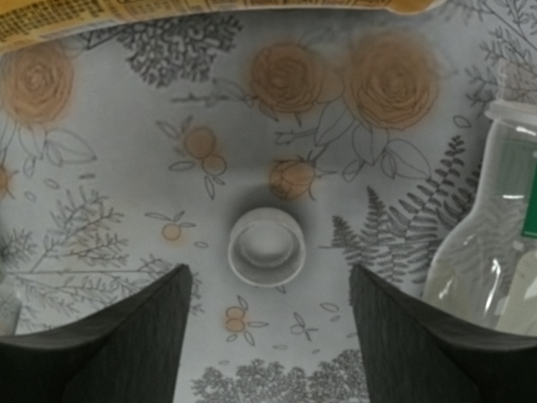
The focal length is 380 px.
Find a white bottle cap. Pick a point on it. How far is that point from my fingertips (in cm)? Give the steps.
Where the fingertips would meet: pixel (268, 259), depth ≈ 13.6 cm
White bottle cap: pixel (276, 261), depth ≈ 16.7 cm
Forward = object depth - fingertip depth = 16.7 - 13.6 = 3.1 cm
Right of the fingertips ≈ 0.2 cm
Down from the fingertips ≈ 0.4 cm
Distance = √(forward² + right² + down²) = √(3.1² + 0.2² + 0.4²) = 3.1 cm
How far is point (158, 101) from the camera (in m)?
0.140
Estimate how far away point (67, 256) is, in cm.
16.7
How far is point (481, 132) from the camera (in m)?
0.149
